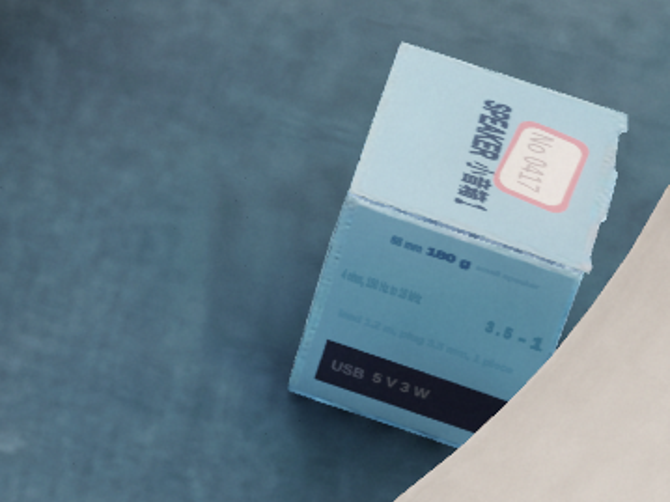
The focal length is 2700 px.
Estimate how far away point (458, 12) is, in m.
0.95
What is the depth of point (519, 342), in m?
0.77
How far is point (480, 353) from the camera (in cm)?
77.9
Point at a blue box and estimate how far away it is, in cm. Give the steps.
Position in the image: (428, 346)
Edges: (402, 429), (518, 80)
Apparent size = √((518 − 402)² + (429 − 80)²) = 368 px
Real size ≈ 11.0 cm
Distance from the camera = focal length × real size ÷ apparent size = 2700 × 11.0 ÷ 368 = 80.7 cm
